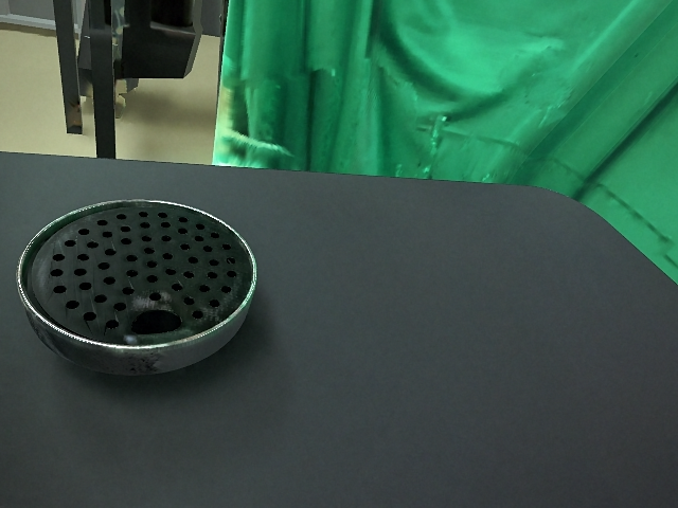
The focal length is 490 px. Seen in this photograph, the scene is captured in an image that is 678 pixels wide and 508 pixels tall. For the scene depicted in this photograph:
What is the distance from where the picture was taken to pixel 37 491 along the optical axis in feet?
0.519

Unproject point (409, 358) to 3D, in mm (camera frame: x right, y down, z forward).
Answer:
(35, 52, 244)

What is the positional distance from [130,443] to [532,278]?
25.9cm

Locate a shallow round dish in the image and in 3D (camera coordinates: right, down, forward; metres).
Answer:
(196,347), at (-0.052, 0.034, 0.178)

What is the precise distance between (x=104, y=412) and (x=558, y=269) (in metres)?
0.296

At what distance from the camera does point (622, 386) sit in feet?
0.875

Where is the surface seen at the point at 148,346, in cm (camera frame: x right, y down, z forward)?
(-6.5, 3.2, 16.7)

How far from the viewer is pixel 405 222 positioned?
0.341m

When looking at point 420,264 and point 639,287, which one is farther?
point 639,287

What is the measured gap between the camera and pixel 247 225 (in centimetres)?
29.3

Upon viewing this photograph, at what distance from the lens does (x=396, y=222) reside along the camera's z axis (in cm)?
33.8

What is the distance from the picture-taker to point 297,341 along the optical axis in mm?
234

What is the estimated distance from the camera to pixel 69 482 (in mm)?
163

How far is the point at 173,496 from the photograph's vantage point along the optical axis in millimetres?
167

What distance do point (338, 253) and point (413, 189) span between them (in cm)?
11.6

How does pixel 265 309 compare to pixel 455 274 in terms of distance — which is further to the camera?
pixel 455 274

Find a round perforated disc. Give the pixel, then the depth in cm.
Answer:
(96,276), 18.8 cm

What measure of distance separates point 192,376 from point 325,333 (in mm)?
67
